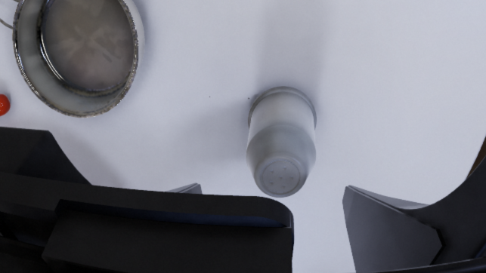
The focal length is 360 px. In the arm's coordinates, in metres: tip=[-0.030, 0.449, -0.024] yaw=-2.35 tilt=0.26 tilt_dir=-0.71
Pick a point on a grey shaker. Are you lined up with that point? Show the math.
Grey shaker: pixel (275, 167)
Spot straight below the gripper: (273, 178)
Gap right in the picture ~ 0.001 m
Gap up in the picture ~ 0.007 m
Picture right, in the arm's axes = (cos(yaw), sin(yaw)) = (cos(-2.35), sin(-2.35)) = (-0.703, -0.711)
Picture up, in the arm's axes = (-sin(yaw), cos(yaw)) = (0.711, -0.703)
Move = gap right * picture right + gap up * picture up = 0.001 * (-0.703, -0.711) + 0.007 * (0.711, -0.703) = (0.004, -0.006) m
Target = tip + move = (-0.030, 0.449) + (0.004, -0.006) = (-0.026, 0.443) m
Distance to move = sqrt(0.004**2 + (-0.006)**2) = 0.007 m
Lined up (within 0.02 m)? 0.007 < 0.02, so yes
